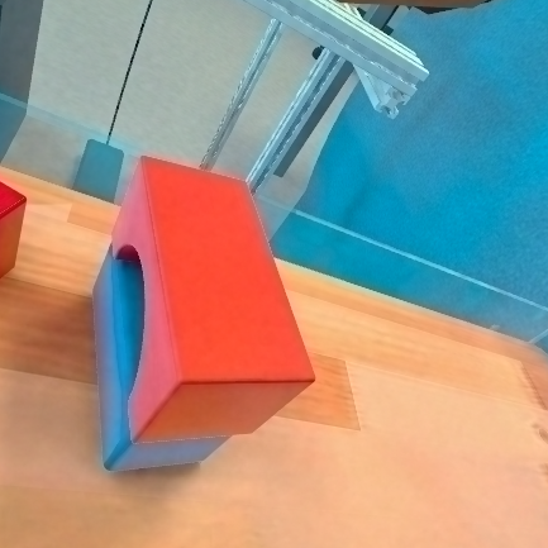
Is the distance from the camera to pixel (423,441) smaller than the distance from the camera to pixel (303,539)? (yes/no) no
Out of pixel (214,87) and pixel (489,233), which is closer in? pixel (489,233)
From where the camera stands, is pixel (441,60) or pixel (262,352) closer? pixel (262,352)
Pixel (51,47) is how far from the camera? about 1223 mm
